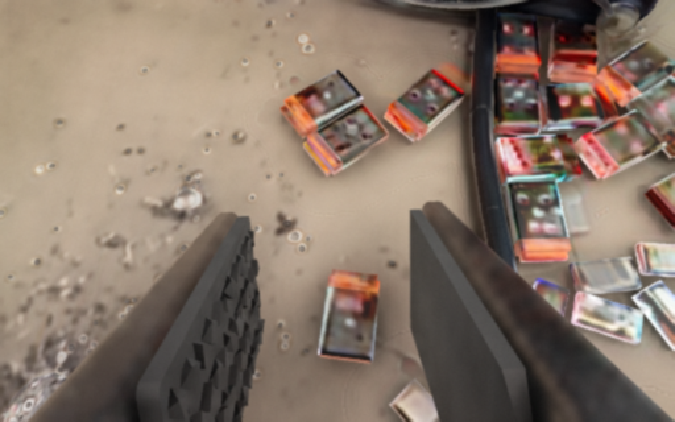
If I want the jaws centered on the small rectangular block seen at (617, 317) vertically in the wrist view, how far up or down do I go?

Around 0.6 inches down, I think.

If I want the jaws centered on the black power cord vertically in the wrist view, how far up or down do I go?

Around 0.3 inches up, I think.

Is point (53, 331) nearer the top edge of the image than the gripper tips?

No.

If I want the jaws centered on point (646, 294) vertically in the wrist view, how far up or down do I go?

Around 0.5 inches down, I think.

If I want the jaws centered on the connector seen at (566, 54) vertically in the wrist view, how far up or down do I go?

Around 1.6 inches up, I think.

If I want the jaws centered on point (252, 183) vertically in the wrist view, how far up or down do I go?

Around 0.3 inches up, I think.

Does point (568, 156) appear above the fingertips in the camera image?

Yes.

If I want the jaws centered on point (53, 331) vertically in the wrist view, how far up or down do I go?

Around 0.8 inches down, I think.

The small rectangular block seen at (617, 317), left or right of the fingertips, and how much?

Should be 2.5 inches right.

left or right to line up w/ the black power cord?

Hmm, right.

